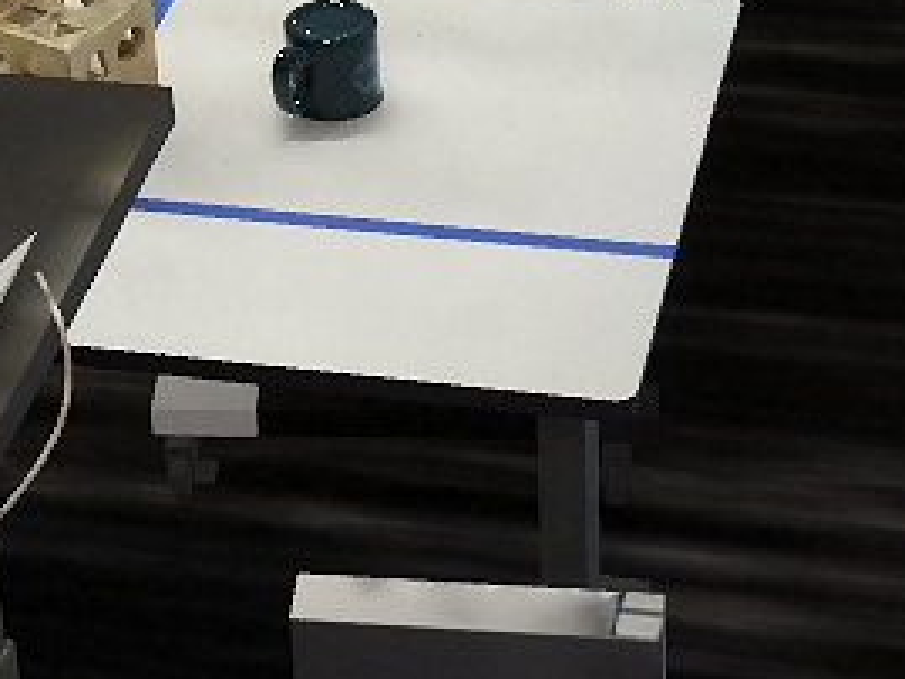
Q: Find the true width of the dark teal mug @ 348,42.
A: 0.11 metres.
Q: Say how far the wooden shape sorter box @ 11,45 is from the dark teal mug @ 348,42.
A: 0.34 metres.
